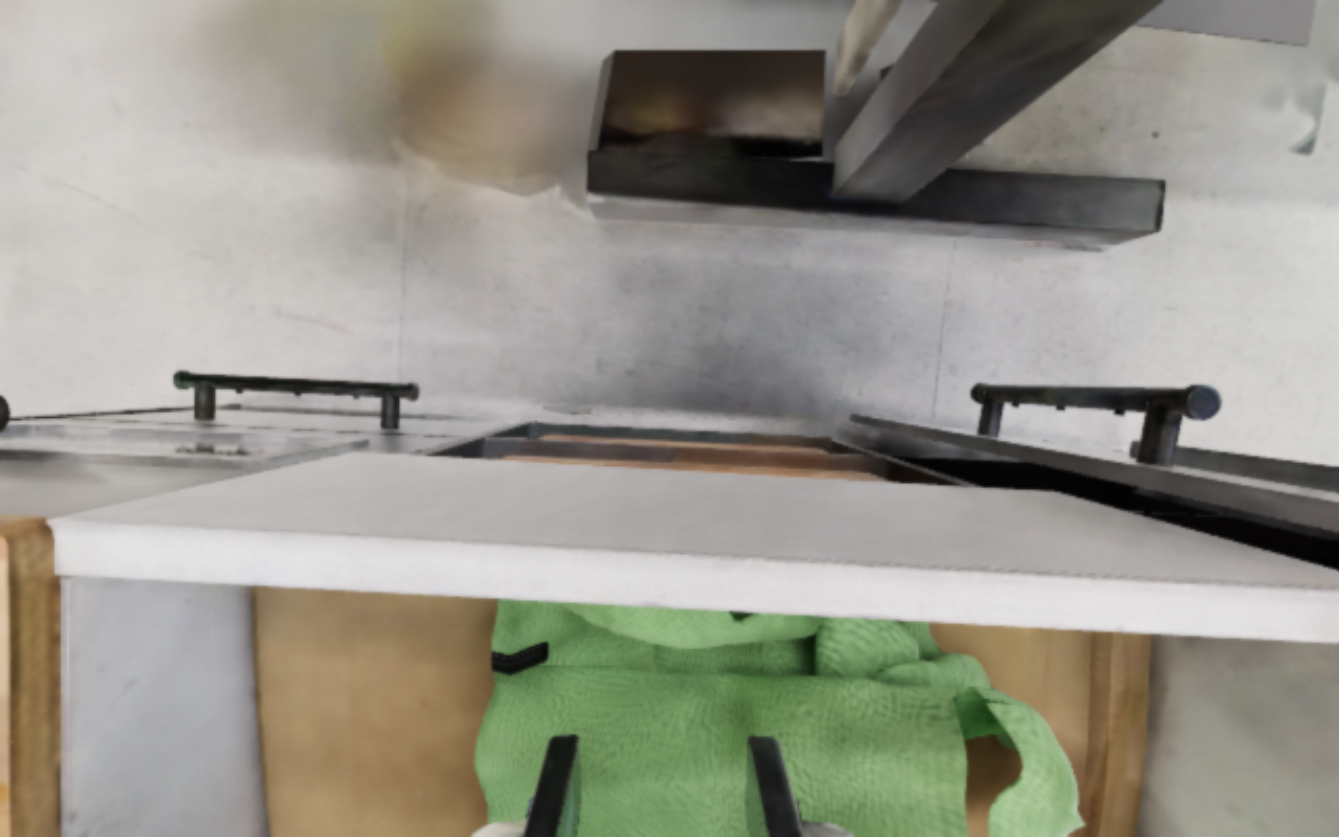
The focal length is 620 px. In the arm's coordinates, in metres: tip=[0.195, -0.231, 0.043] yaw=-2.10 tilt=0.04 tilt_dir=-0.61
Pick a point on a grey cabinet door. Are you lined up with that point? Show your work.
Grey cabinet door: pixel (1287, 482)
Going straight down, the gripper lands at: (664, 655)
Offset right in the image ~ 0.304 m
Offset up in the image ~ 0.048 m
Image right, in the arm's axes = (cos(yaw), sin(yaw)) = (cos(-2.10), sin(-2.10)) = (-0.505, -0.863)
Image up, in the arm's axes = (-sin(yaw), cos(yaw)) = (0.863, -0.505)
Move = offset right * image right + offset up * image up = 0.304 * (-0.505, -0.863) + 0.048 * (0.863, -0.505) = (-0.112, -0.287) m
Target = tip + move = (0.195, -0.231) + (-0.112, -0.287) = (0.083, -0.518) m
Length of the move = sqrt((-0.112)**2 + (-0.287)**2) = 0.308 m
Lined up (within 0.02 m)? 0.308 >= 0.02, so no
